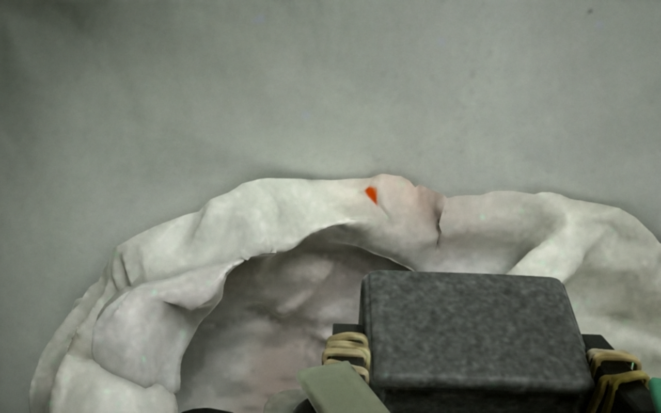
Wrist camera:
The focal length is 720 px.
How far from the camera would you say the point at x=145, y=407 is? Report lengths in millimetres. Return JSON.
Answer:
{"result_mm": 322}
What's the camera's distance to the point at x=351, y=15? Report lengths in millimetres. Return JSON.
Answer:
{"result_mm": 324}
Range to the point at x=408, y=172? Report lengths in millimetres. Return JSON.
Answer:
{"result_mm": 372}
Camera distance of the point at x=130, y=329? Report lengths in millimetres. Return JSON.
Answer:
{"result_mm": 314}
Tell me the distance from the viewpoint to the point at x=261, y=37. Report lengths in millimetres. Return JSON.
Answer:
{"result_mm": 331}
Is it more than 800 mm from the camera to the point at x=403, y=143? Return JSON.
Answer:
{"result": false}
